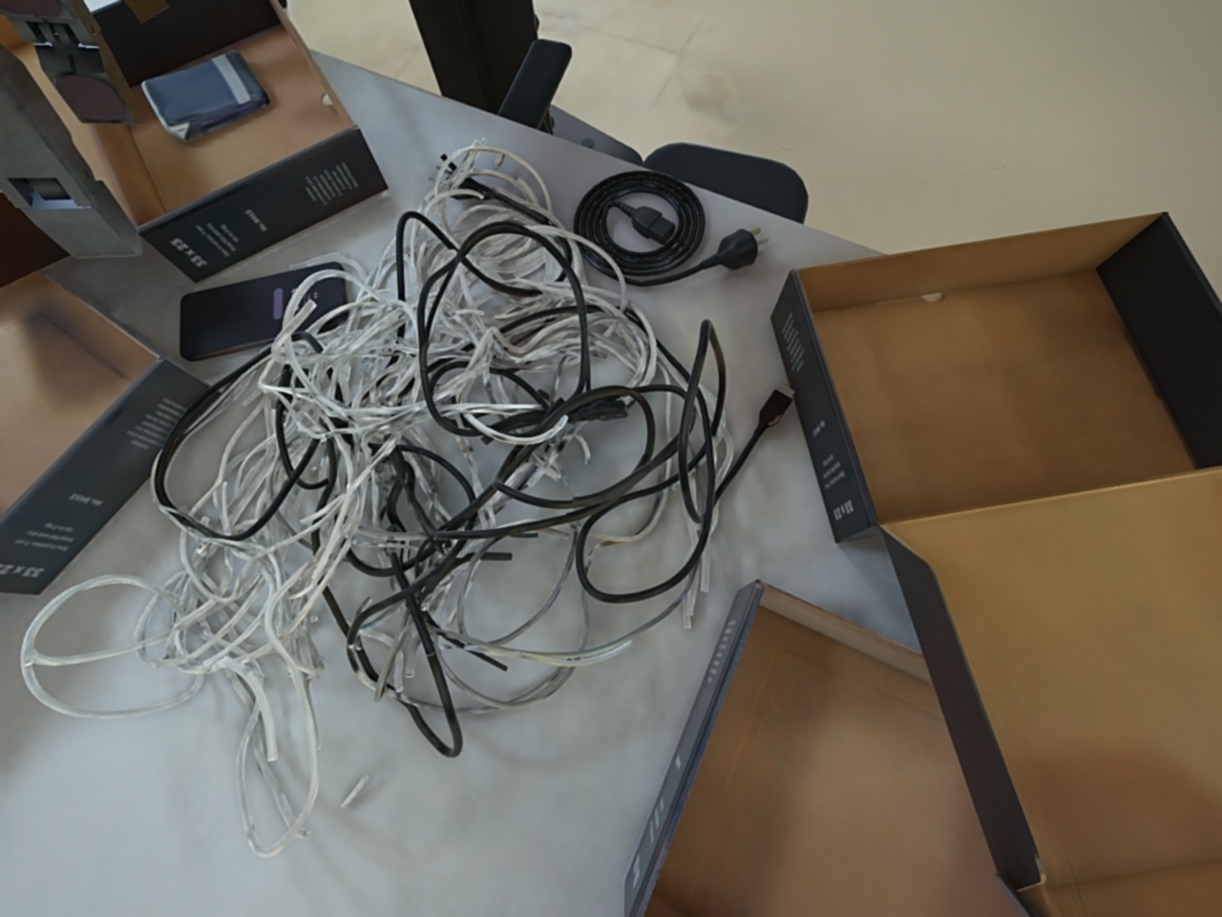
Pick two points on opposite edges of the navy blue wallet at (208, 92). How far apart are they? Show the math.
Actual size: about 11.9 cm
Edges: (157, 115), (253, 73)
Size in the image = sqrt((253 - 157)^2 + (115 - 73)^2) = 105 px
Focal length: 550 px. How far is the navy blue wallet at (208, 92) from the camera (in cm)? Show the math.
Distance = focal length * actual size / size in the image = 550 * 11.9 / 105 = 62.3 cm
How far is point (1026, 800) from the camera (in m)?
0.346
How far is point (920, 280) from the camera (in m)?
0.529
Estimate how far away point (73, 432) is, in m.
0.544
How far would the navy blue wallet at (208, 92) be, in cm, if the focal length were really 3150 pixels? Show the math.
Distance = focal length * actual size / size in the image = 3150 * 11.9 / 105 = 357.0 cm
